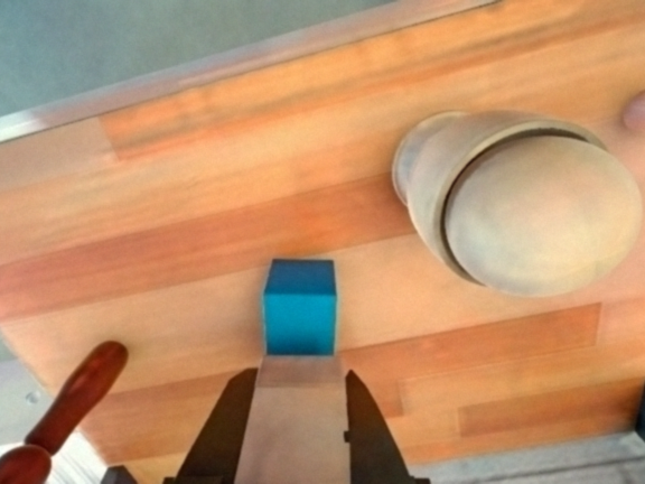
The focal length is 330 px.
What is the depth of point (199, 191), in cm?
13.9
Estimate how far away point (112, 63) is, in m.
0.592
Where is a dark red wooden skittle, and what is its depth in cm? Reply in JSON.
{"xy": [82, 400], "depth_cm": 14.3}
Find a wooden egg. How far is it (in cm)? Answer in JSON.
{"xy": [572, 227], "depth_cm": 6.3}
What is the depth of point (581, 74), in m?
0.120
